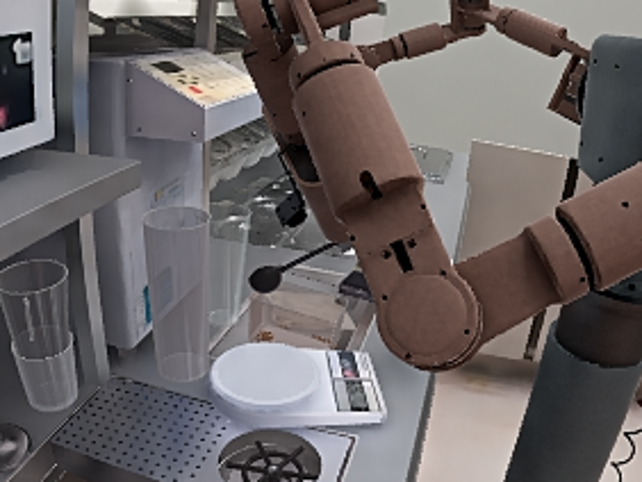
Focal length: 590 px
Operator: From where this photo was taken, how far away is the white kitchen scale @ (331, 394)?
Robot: Around 72.0 cm.
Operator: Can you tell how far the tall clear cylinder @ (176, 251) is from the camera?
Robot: Around 67.8 cm.
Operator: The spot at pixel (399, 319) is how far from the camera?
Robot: Around 36.4 cm.
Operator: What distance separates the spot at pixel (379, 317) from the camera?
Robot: Around 37.1 cm.
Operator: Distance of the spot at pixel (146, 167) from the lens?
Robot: Around 74.9 cm.
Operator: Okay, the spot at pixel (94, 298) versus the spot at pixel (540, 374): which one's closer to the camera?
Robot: The spot at pixel (94, 298).
